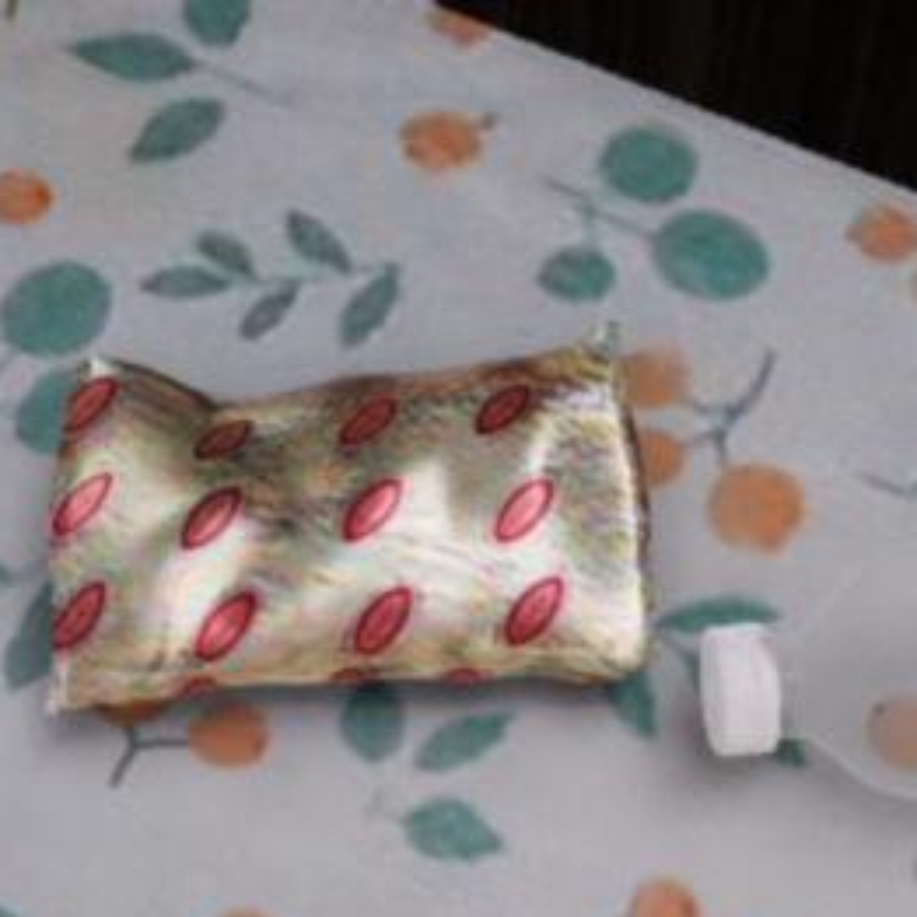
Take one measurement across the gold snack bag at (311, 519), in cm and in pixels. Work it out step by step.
True span: about 15.0 cm
Opposite edges: (49, 535), (647, 499)
Span in pixels = sqrt((647 - 49)^2 + (535 - 499)^2) = 599 px
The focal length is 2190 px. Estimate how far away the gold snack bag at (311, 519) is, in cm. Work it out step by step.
Distance = focal length * true span / span in pixels = 2190 * 15.0 / 599 = 54.8 cm
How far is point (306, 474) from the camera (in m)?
0.545
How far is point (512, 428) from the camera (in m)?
0.552
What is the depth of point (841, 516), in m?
0.597
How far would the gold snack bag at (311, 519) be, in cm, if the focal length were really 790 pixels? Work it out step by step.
Distance = focal length * true span / span in pixels = 790 * 15.0 / 599 = 19.8 cm
